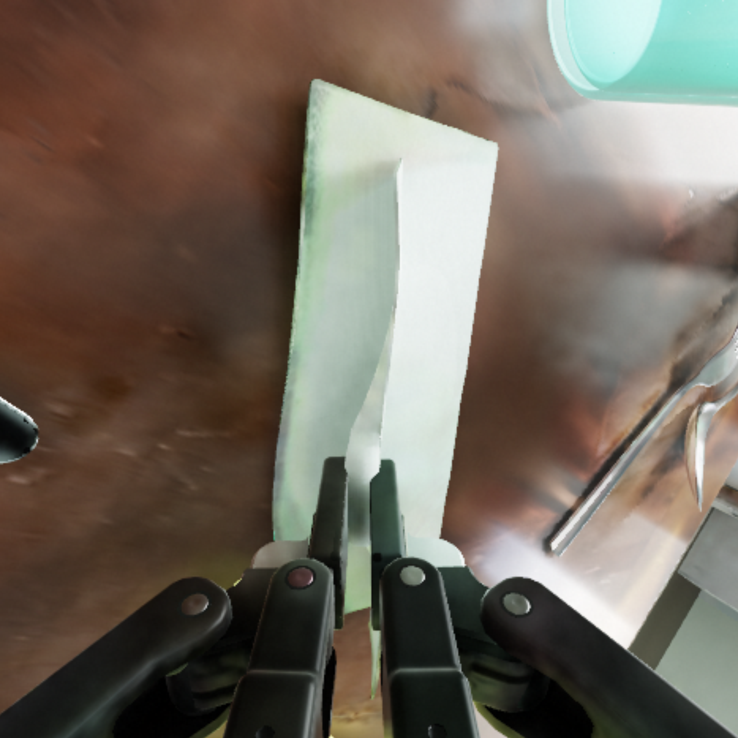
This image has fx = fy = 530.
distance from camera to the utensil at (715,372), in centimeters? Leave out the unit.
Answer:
30.4
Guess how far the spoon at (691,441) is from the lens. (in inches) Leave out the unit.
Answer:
12.5
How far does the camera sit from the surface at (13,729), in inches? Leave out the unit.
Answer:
3.0
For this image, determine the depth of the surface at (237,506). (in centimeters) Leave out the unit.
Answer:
15.8
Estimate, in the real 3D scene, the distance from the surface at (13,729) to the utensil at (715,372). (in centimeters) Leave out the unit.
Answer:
34.0
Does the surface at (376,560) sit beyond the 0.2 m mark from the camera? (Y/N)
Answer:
N.
